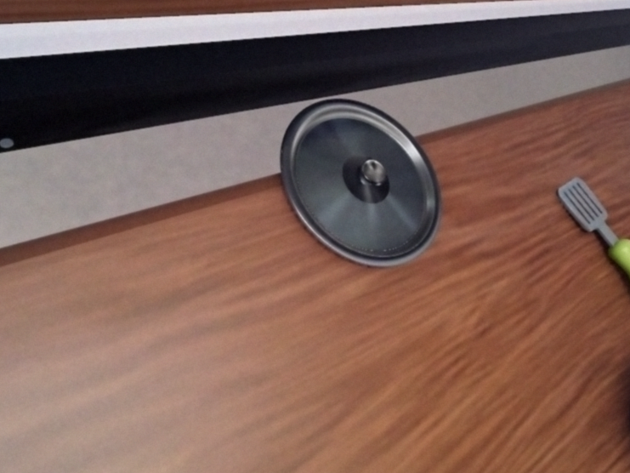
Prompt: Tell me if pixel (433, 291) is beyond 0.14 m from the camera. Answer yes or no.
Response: yes

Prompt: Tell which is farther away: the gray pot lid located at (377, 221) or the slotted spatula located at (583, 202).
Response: slotted spatula

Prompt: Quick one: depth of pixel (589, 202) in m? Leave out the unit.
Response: 0.328

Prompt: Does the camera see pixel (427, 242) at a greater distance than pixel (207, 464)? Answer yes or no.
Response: yes

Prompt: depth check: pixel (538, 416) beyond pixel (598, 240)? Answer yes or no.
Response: no

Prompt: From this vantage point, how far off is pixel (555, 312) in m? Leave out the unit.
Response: 0.277

